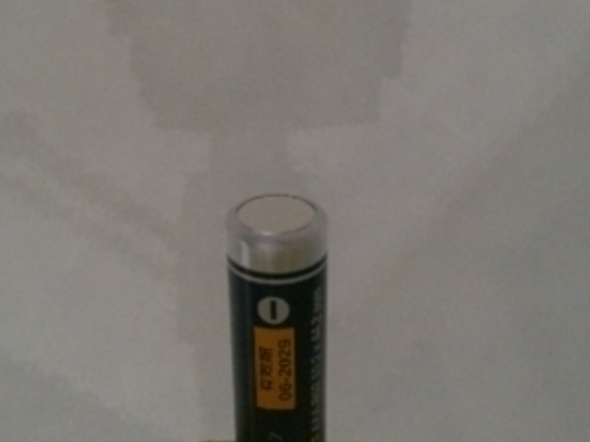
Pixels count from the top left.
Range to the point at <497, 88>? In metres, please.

About 0.129 metres.

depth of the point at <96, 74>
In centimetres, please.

I'd say 12.5 centimetres.

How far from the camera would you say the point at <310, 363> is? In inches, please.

It's roughly 3.2 inches from the lens.

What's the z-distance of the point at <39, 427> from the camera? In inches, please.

Close to 6.4 inches.

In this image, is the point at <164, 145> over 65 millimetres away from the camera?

Yes.

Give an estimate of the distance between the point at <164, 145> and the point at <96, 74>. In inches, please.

Just about 0.6 inches.

